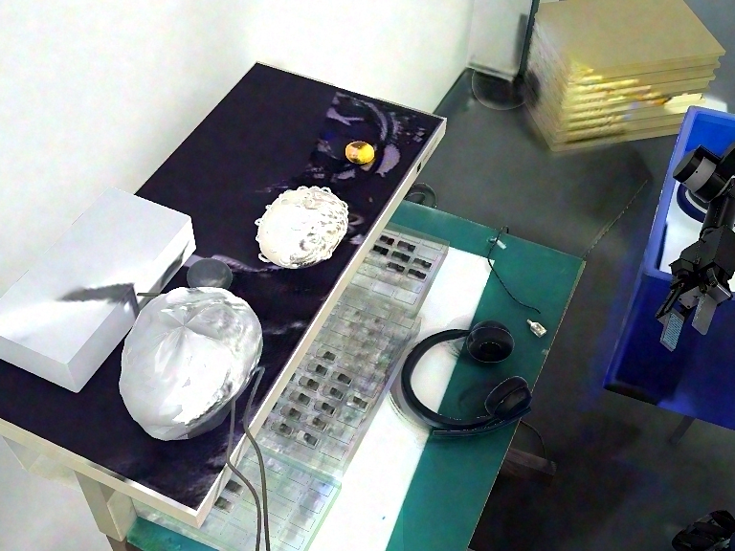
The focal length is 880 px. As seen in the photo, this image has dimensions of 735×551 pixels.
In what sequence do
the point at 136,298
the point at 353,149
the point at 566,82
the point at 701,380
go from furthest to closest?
the point at 566,82, the point at 701,380, the point at 353,149, the point at 136,298

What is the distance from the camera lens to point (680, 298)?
1.350m

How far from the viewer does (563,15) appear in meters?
2.712

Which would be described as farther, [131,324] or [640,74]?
[640,74]

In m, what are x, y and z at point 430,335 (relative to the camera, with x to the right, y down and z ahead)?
(0.097, 0.093, 1.367)

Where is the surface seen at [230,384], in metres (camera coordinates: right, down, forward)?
(-0.155, 0.123, 0.993)

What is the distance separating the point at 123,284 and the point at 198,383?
18.5cm

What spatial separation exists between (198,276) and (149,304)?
10.8 centimetres

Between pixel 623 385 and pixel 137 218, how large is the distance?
1.053m

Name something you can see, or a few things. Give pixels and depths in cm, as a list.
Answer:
- white box [94,280]: 106.8 cm
- black headphones [498,341]: 129.1 cm
- clear tray [384,328]: 132.6 cm

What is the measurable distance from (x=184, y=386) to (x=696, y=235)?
1.128 meters

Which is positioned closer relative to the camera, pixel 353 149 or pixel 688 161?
pixel 353 149

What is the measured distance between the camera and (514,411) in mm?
1235

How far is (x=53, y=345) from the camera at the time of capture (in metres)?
1.004

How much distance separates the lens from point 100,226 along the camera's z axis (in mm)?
1127

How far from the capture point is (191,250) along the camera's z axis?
1.180 meters

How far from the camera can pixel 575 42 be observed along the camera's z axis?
8.605 feet

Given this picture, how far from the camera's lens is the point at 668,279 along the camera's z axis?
1.502m
